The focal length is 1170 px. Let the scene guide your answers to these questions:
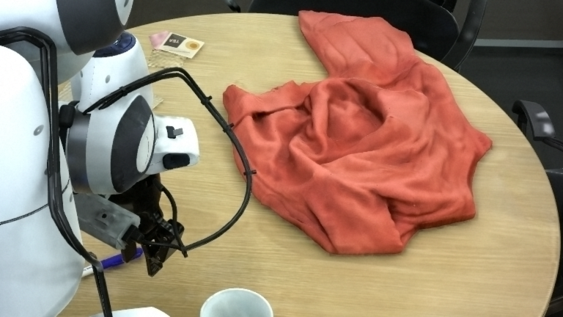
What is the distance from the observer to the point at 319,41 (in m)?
2.00

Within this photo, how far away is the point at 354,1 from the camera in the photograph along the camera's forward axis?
8.434 ft

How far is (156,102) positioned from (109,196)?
57.7 cm

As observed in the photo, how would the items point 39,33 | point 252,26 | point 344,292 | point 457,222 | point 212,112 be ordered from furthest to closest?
point 252,26
point 457,222
point 344,292
point 212,112
point 39,33

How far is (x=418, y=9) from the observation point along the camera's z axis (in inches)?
100.52

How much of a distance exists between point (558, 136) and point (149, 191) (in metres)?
1.81

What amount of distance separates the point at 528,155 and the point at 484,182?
10.0 centimetres

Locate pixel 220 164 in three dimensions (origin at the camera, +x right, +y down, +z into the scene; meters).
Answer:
(-0.094, 0.010, 1.802)

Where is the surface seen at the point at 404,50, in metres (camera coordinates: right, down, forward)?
(0.208, -0.182, 1.991)

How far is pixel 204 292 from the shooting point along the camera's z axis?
1.61 m

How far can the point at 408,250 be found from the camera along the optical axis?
168.4 cm

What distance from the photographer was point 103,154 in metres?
1.19

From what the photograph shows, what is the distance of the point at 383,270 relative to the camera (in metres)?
1.65

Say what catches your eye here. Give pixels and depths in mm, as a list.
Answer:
- chair (533, 112): 2012 mm
- pink paper (155, 38): 2025 mm
- coral red cloth (335, 144): 1776 mm

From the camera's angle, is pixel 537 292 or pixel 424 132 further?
pixel 424 132

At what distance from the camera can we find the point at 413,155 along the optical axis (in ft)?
5.70

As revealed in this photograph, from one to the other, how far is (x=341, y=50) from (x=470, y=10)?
0.45 meters
